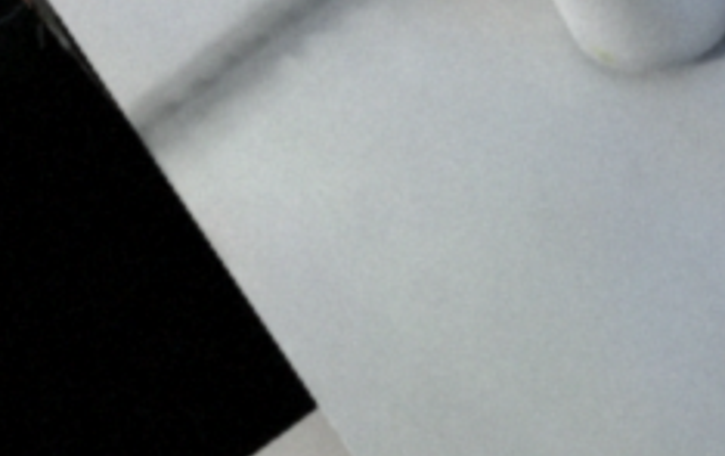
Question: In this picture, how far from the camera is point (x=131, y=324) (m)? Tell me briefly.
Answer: 2.59 m, roughly.

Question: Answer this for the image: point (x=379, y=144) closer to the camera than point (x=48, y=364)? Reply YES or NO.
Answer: YES

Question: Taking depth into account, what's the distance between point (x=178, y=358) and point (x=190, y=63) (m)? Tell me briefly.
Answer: Straight line: 1.08 m.

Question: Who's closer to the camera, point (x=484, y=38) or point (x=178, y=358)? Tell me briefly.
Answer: Should be point (x=484, y=38).

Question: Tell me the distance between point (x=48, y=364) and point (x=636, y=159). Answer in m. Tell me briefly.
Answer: My estimate is 1.43 m.

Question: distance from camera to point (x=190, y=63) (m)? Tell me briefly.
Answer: 1.48 m from the camera.

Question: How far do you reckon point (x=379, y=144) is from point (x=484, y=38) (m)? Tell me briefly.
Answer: Roughly 0.09 m in a straight line.

